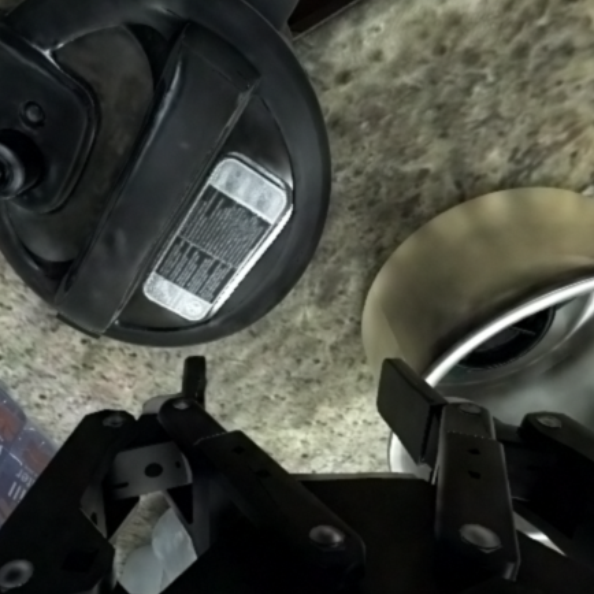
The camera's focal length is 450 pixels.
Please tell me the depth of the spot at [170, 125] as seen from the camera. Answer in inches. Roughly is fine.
8 inches from the camera.
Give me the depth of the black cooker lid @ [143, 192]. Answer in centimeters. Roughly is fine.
About 20 centimeters from the camera.
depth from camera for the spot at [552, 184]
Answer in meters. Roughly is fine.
Maybe 0.33 meters.
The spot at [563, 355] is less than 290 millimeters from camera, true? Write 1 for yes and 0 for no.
0
